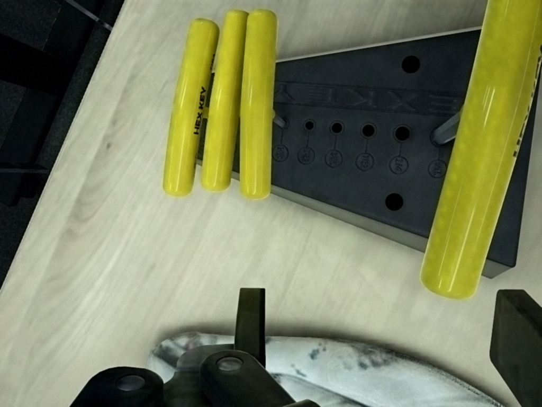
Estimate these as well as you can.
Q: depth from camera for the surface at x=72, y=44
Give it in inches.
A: approximately 46.8in
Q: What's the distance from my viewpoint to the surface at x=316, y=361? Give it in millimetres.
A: approximately 364mm
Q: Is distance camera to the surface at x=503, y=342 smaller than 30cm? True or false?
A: true
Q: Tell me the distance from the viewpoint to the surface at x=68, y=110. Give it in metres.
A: approximately 1.303m
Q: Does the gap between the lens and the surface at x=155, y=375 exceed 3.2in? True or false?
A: true
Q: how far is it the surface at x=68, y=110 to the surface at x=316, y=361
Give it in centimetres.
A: approximately 108.7cm
